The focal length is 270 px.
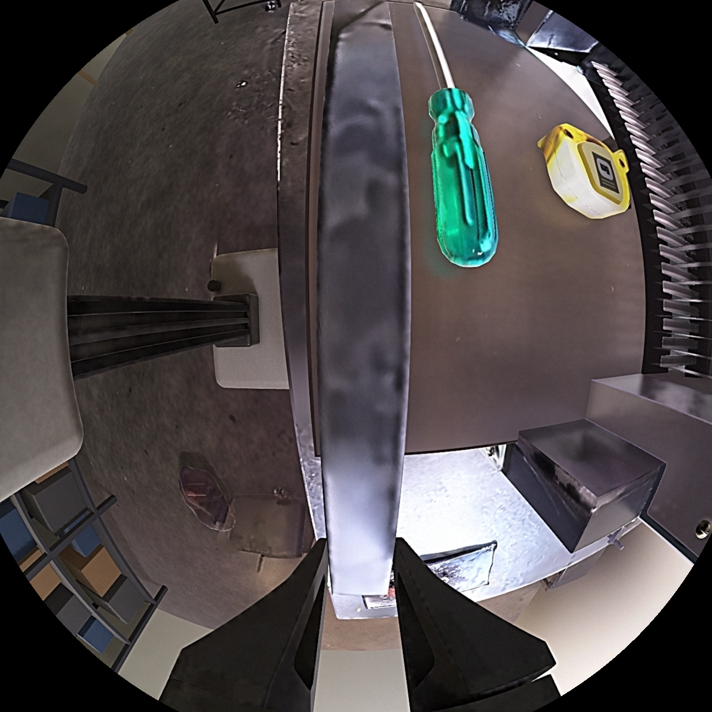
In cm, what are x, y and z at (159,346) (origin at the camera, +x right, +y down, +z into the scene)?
(-31.0, -1.5, 35.5)

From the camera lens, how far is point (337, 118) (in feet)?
0.218

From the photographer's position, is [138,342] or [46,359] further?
[138,342]

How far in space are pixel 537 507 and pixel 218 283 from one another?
94.1 cm

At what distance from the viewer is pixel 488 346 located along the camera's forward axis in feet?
0.382

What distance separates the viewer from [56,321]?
0.331 ft

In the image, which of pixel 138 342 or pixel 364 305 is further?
pixel 138 342

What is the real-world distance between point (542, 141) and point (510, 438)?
0.545ft

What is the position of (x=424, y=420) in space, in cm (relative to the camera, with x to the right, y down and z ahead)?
(3.2, 3.0, 12.1)

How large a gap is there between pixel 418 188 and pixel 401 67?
3.55 inches

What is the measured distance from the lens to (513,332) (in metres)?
0.116

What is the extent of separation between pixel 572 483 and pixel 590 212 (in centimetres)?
14.0

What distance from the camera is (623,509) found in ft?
0.214

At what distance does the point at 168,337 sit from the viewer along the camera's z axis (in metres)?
0.397

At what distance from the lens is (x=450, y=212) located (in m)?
0.090

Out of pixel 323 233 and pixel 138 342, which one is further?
pixel 138 342

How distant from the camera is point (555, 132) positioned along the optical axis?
0.261 feet
